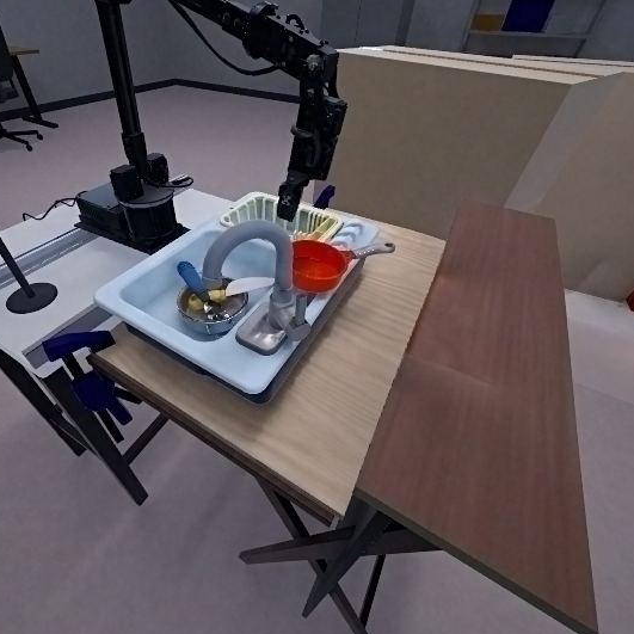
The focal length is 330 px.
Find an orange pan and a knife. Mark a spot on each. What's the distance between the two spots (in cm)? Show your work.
Orange pan: pixel (318, 259), depth ~ 49.0 cm
Knife: pixel (217, 297), depth ~ 47.9 cm
Gap across the image ~ 15.8 cm
Depth gap = 49.0 - 47.9 = 1.1 cm
Straight-line distance = sqrt(gap across the image**2 + depth gap**2) = sqrt(15.8**2 + 1.1**2) = 15.8 cm
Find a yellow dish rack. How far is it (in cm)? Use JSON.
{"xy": [328, 225], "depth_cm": 59.1}
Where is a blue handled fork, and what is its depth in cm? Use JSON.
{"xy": [188, 272], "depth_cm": 48.6}
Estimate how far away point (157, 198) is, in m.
0.560
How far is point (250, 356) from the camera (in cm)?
36.0
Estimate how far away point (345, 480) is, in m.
0.346
